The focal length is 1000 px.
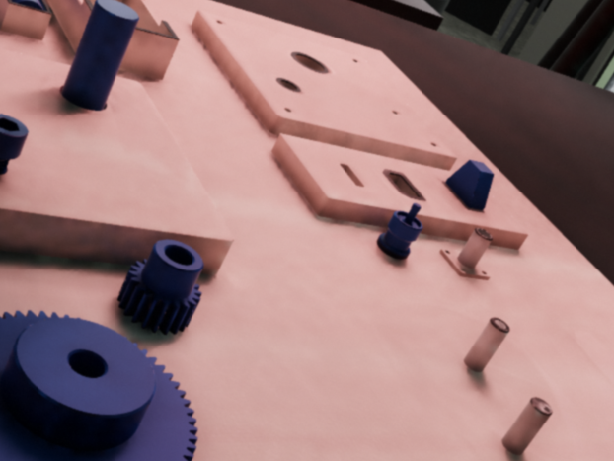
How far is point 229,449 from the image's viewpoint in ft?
0.84

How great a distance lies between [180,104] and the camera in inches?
16.91

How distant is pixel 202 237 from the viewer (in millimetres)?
313

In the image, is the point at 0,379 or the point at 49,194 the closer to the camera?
the point at 0,379

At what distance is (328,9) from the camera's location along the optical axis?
0.71 metres

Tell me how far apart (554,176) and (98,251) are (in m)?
0.38

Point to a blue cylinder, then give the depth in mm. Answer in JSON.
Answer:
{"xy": [101, 58], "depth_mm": 344}

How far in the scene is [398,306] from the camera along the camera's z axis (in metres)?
0.36

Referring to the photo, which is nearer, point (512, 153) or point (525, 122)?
point (512, 153)

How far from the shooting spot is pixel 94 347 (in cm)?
23.2

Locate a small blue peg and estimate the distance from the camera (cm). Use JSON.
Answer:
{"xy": [409, 232], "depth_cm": 39.1}

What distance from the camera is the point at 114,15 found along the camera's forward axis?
0.34 meters

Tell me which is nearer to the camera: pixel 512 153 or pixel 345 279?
pixel 345 279

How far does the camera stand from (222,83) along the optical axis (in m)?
0.47

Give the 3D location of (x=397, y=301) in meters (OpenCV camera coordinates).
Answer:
(0.033, 0.026, 0.366)

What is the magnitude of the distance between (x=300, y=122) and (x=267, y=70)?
0.05m

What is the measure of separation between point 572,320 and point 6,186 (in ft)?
0.81

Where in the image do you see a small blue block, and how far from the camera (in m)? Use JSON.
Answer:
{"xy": [472, 193], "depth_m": 0.453}

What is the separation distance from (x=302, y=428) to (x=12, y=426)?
8.9 centimetres

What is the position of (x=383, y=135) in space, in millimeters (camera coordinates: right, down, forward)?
(37, -46, 485)
